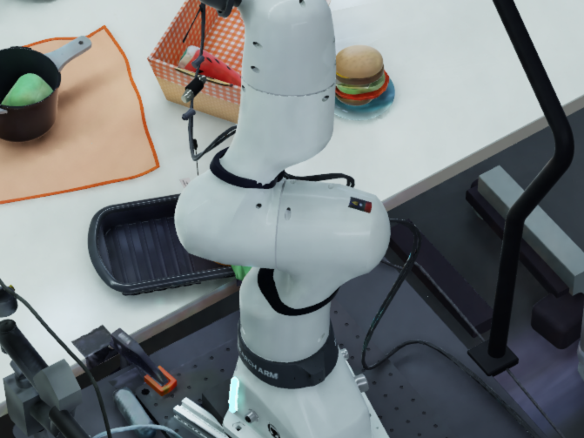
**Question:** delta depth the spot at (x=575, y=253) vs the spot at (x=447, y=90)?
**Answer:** Roughly 0.70 meters.

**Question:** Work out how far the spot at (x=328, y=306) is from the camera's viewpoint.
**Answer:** Roughly 3.81 meters.

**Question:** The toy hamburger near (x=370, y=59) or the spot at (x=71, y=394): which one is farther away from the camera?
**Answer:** The toy hamburger near (x=370, y=59).

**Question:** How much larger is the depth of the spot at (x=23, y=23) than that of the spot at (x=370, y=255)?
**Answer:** Roughly 0.80 meters.

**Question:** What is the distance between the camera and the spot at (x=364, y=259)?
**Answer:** Roughly 3.68 meters.

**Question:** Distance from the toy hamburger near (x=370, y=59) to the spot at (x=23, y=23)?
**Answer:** Roughly 0.52 meters.

